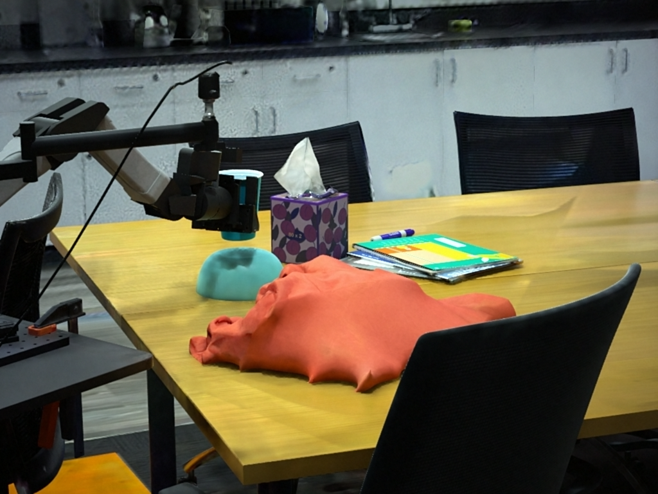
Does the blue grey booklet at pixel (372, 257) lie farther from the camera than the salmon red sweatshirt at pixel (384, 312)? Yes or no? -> yes
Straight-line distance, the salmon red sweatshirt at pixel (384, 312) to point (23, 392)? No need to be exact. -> 0.6 m
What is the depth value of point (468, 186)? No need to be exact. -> 3.8 m
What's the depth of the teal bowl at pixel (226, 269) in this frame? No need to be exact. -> 2.7 m
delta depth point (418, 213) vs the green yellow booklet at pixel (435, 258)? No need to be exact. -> 0.5 m
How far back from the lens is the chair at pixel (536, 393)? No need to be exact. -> 1.7 m
